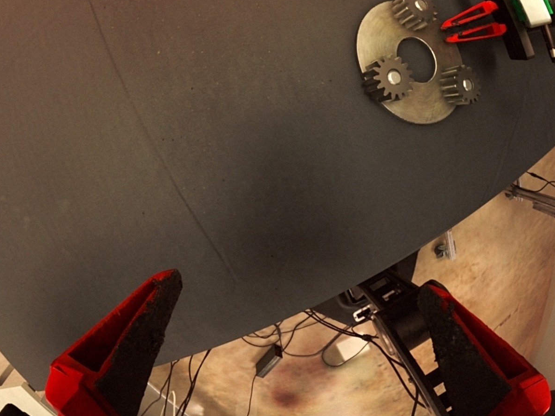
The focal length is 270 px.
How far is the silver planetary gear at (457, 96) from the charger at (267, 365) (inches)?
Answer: 59.4
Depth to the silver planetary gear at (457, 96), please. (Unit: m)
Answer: 0.213
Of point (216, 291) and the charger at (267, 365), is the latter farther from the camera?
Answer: Yep
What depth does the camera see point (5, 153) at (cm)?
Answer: 19.6
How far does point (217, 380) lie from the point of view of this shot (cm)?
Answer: 144.4
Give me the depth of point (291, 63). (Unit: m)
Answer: 0.216
